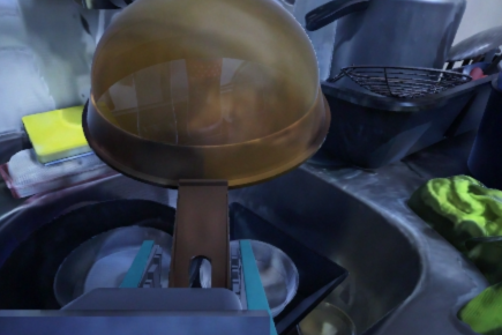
[INFO] left or right from the jaws to the green cloth at (462,202): Right.
[INFO] forward reach from the jaw tips to the green cloth at (462,202): 19.5 cm.
